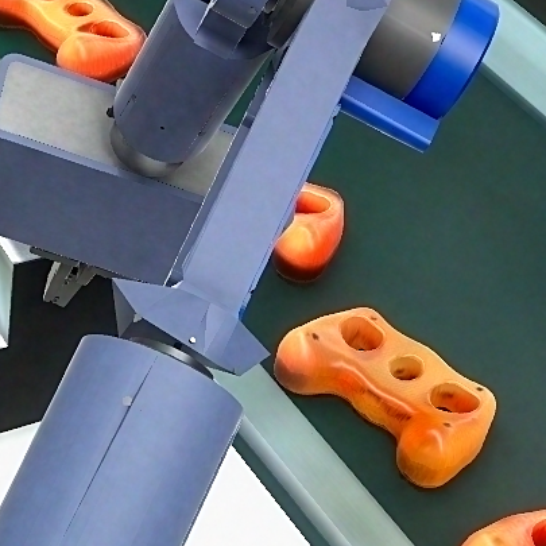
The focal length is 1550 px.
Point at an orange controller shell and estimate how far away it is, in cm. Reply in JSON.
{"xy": [418, 378], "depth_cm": 101.4}
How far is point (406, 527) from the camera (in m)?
0.961
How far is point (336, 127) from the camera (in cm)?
124.3
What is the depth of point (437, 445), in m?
0.958
